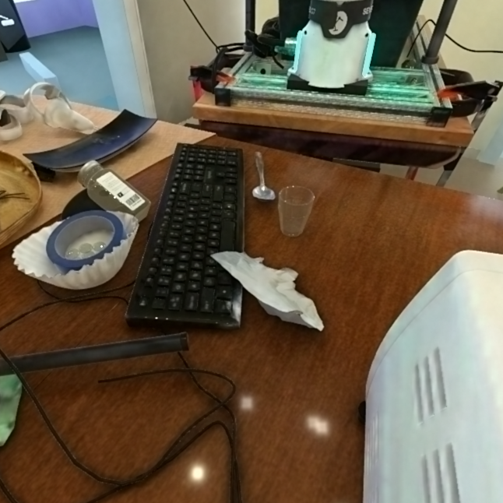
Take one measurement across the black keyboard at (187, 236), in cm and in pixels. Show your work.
True size ≈ 13.8 cm
Edges: (149, 234), (243, 240)
Size in pixels = √((243 − 149)² + (240 − 234)²) = 94 px
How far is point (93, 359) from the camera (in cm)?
33.1
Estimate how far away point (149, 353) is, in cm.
33.4
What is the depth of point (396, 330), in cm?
24.8
